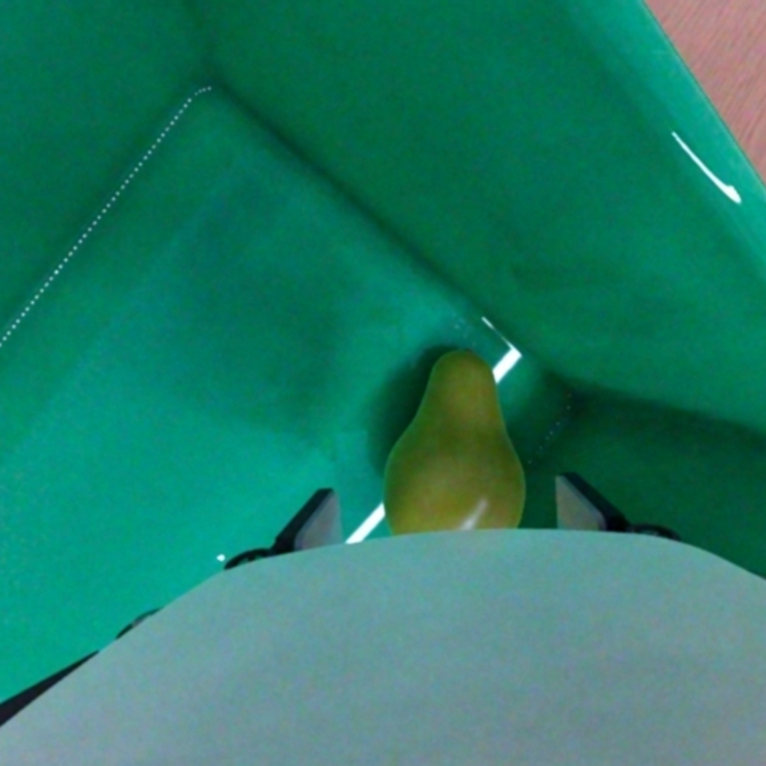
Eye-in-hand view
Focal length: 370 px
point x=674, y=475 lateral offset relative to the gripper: Right by 98 mm.
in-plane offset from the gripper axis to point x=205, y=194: Left by 101 mm, up by 128 mm.
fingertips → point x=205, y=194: 164 mm.
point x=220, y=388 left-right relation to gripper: Left.
